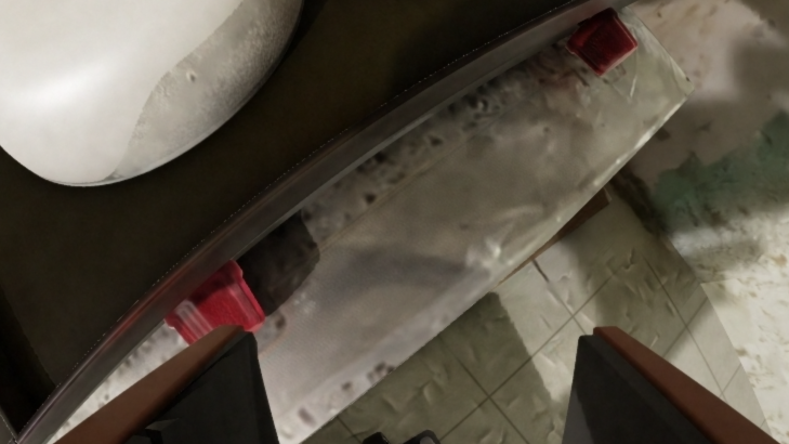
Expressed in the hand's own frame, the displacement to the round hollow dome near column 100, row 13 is 9.8 cm left, 9.5 cm up and 4.2 cm forward.
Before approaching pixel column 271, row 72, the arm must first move 5.8 cm left and 8.1 cm up.
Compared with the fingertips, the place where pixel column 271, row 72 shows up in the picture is higher.
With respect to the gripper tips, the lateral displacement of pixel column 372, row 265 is 2.4 cm left.
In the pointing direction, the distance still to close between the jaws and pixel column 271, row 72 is 10.1 cm.
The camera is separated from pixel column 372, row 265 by 21.3 cm.
